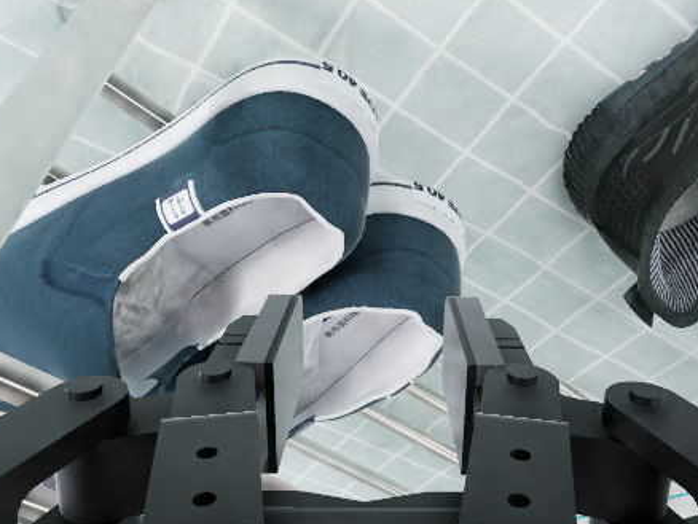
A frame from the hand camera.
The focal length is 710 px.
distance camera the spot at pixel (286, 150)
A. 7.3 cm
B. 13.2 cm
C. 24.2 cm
C

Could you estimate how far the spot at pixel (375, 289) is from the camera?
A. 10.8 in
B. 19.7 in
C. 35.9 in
A

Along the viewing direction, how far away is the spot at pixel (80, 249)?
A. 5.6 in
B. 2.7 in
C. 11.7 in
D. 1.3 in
C

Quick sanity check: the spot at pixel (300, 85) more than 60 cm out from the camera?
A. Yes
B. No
B

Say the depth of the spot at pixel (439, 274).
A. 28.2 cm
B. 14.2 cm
A

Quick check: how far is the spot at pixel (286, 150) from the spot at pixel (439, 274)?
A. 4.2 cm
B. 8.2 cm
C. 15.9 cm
B

